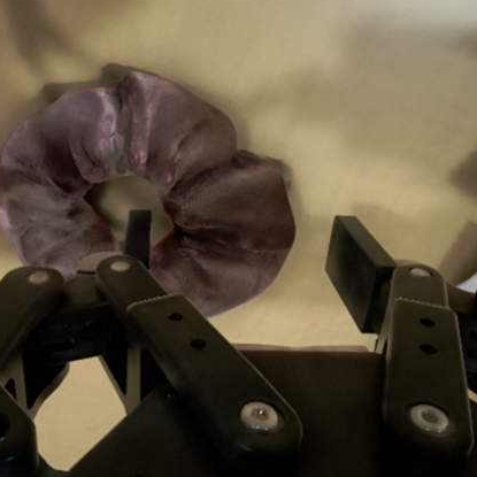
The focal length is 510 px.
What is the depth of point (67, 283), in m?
0.125
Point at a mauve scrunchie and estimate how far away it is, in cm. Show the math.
Location: (183, 148)
Edge pixels: (0, 148), (295, 227)
Size in the image = √((295 - 0)² + (227 - 148)²) = 305 px
Physical size ≈ 10.3 cm
Depth = focal length × physical size / size in the image = 510 × 10.3 / 305 = 17.2 cm
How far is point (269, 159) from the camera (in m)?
0.184
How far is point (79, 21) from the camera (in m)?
0.157
